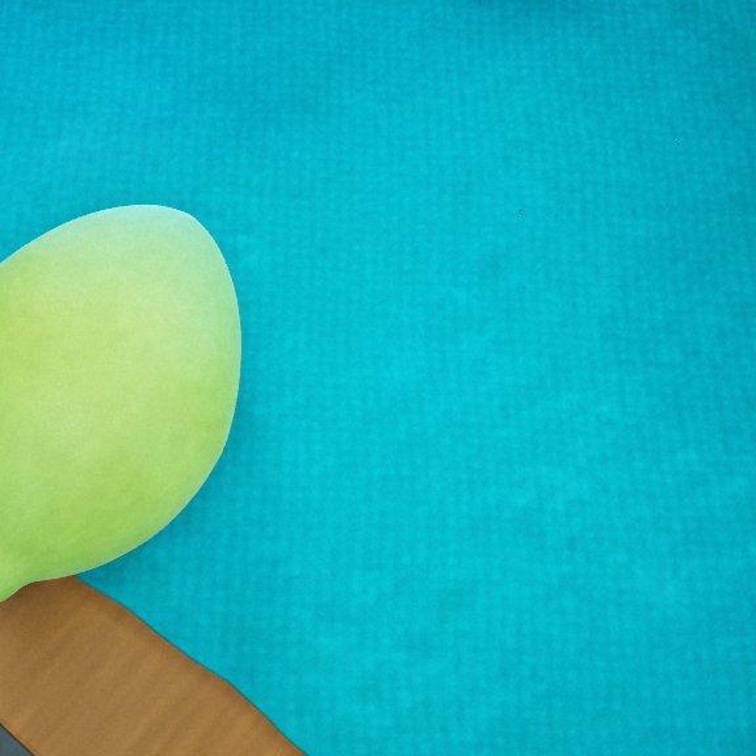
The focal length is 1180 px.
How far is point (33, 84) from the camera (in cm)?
24.4
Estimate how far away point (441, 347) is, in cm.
22.2
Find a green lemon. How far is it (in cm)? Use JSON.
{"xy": [49, 411], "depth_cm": 16.3}
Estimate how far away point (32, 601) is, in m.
0.202
